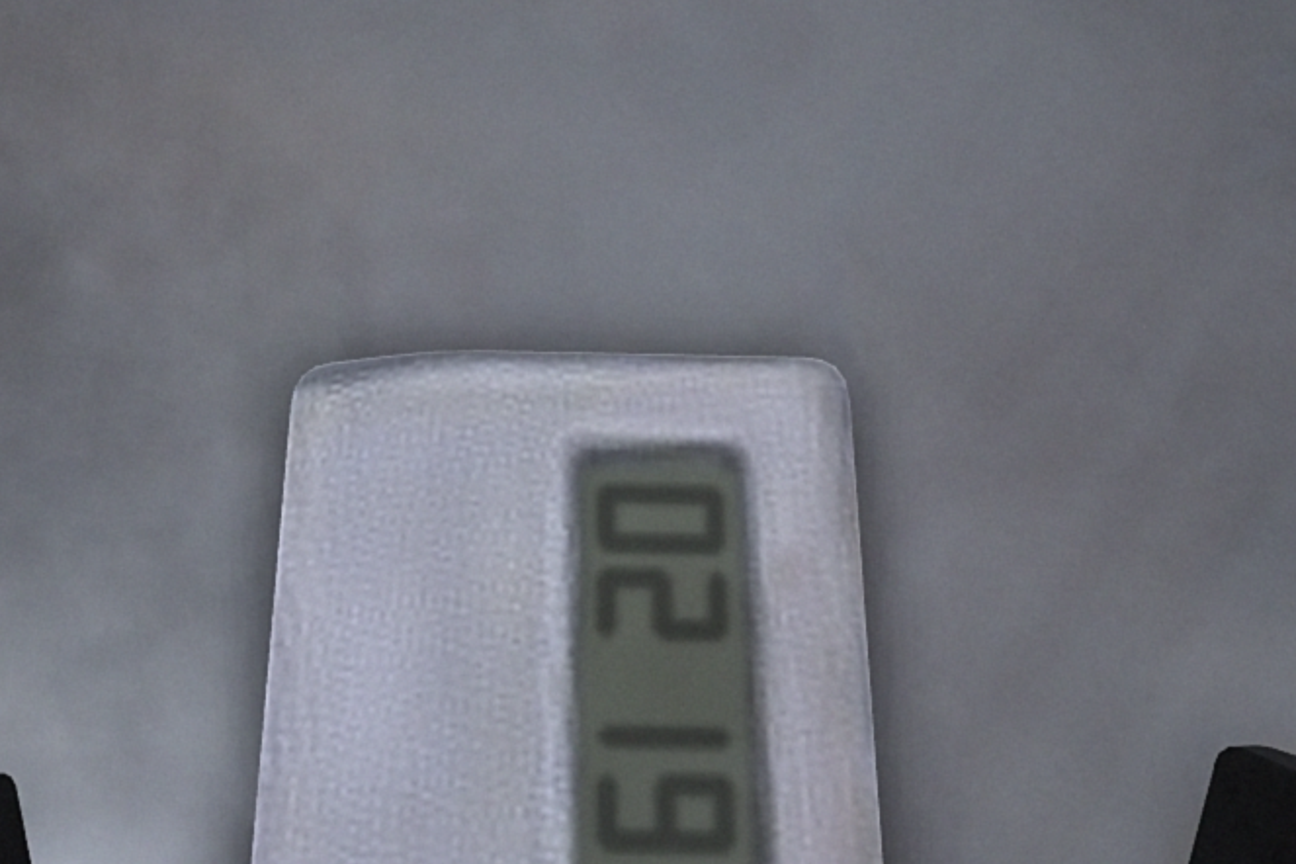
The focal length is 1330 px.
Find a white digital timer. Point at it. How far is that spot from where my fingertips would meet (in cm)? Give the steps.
Where the fingertips would meet: at (604, 839), depth: about 9.1 cm
White digital timer: at (612, 575), depth: about 11.5 cm
Ahead = object depth - fingertip depth = 11.5 - 9.1 = 2.4 cm
Right of the fingertips: about 0.2 cm
Down from the fingertips: about -1.7 cm
Straight-line distance = sqrt(ahead^2 + right^2 + down^2) = sqrt(2.4^2 + 0.2^2 + (-1.7)^2) = 2.9 cm
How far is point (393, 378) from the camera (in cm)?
12.3
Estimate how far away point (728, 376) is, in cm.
12.2
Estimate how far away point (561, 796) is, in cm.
10.8
